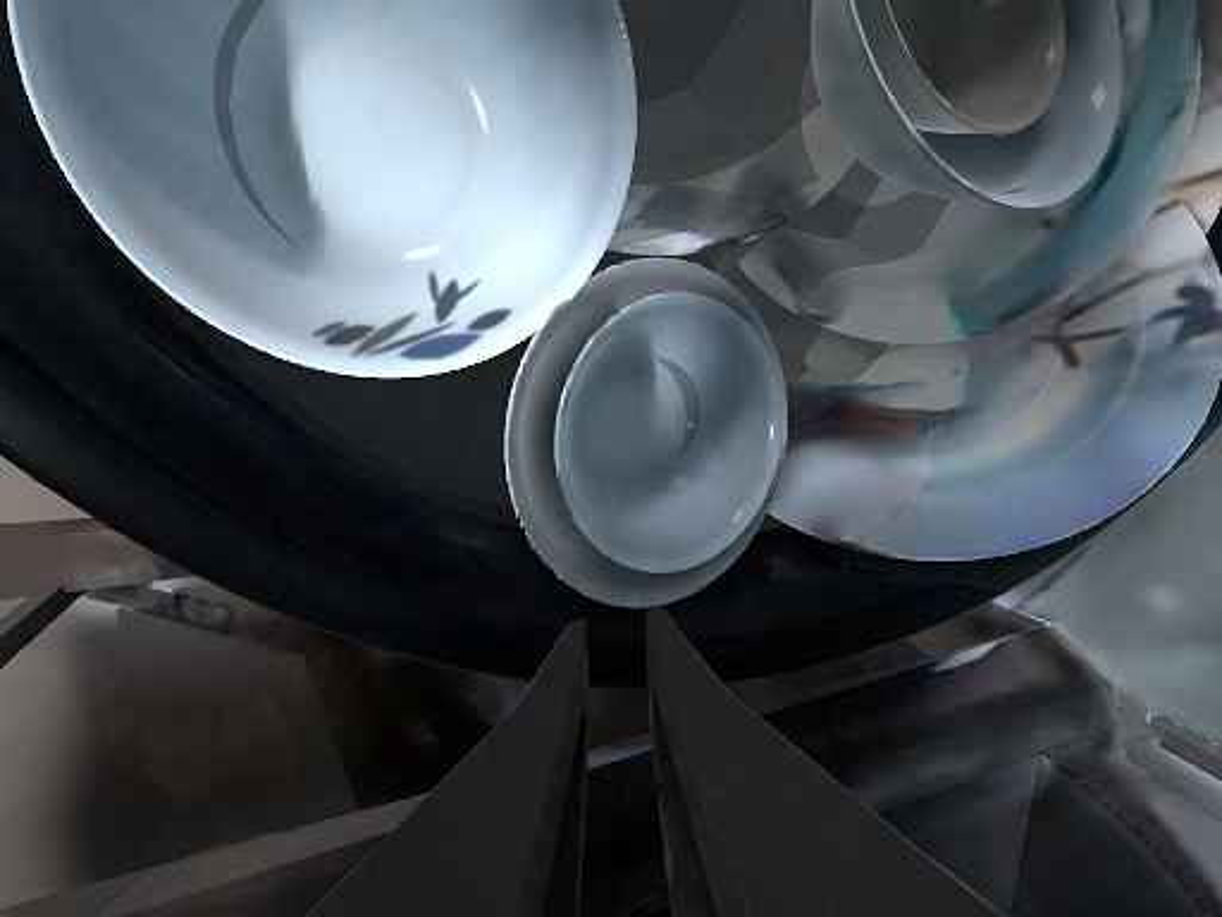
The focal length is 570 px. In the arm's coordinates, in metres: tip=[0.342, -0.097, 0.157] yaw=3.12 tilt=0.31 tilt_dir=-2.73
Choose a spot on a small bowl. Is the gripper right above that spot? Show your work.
Small bowl: at (681, 500)
Going straight down, the gripper lands at: (527, 464)
Error right in the image ≈ 0.071 m
Error up in the image ≈ -0.030 m
Image right, in the arm's axes = (cos(yaw), sin(yaw)) = (cos(3.12), sin(3.12)) = (-1.000, 0.022)
Image up, in the arm's axes = (-sin(yaw), cos(yaw)) = (-0.022, -1.000)
Move = error right × image right + error up × image up = 0.071 × (-1.000, 0.022) + (-0.030) × (-0.022, -1.000) = (-0.070, 0.032) m
New position = tip + move = (0.342, -0.097) + (-0.070, 0.032) = (0.272, -0.065) m
Length of the move = √((-0.070)² + 0.032²) = 0.077 m
Lined up (within 0.02 m)? 0.077 ≥ 0.02, so no
